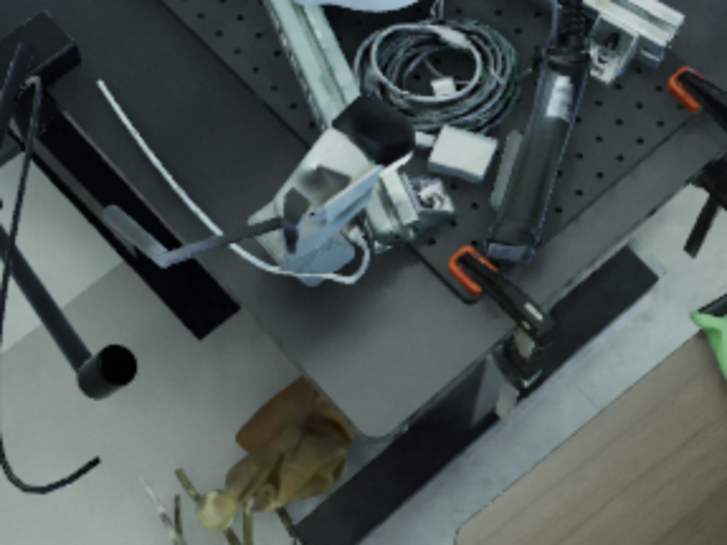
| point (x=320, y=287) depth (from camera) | 119.0 centimetres |
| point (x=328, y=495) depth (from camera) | 184.3 centimetres |
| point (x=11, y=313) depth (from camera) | 193.9 centimetres |
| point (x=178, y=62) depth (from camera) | 128.0 centimetres |
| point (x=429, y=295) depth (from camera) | 118.8 centimetres |
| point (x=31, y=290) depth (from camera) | 93.2 centimetres |
